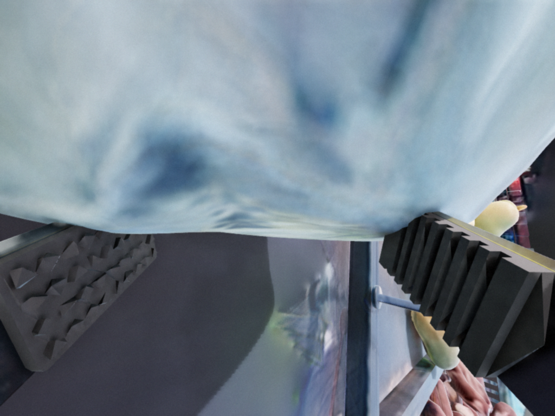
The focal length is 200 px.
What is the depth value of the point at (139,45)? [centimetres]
Depth: 2 cm.
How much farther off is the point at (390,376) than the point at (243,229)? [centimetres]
Close to 31 cm.
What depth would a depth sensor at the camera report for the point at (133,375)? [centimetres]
Roughly 11 cm from the viewpoint.
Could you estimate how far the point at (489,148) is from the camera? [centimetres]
Roughly 4 cm from the viewpoint.
